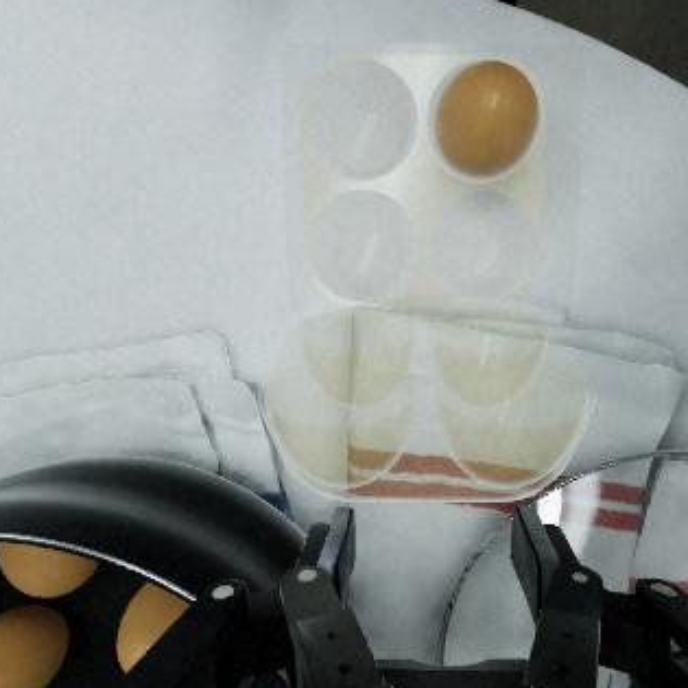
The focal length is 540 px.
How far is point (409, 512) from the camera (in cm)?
26.9
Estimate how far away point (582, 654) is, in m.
0.10
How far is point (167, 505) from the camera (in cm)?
21.1
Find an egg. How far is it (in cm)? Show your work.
Position in the image: (483, 147)
Endpoints: (434, 120), (538, 120)
Size in pixels = 538 - 434 = 104 px
Physical size ≈ 3.9 cm
Depth = focal length * physical size / size in pixels = 540 * 3.9 / 104 = 20.2 cm
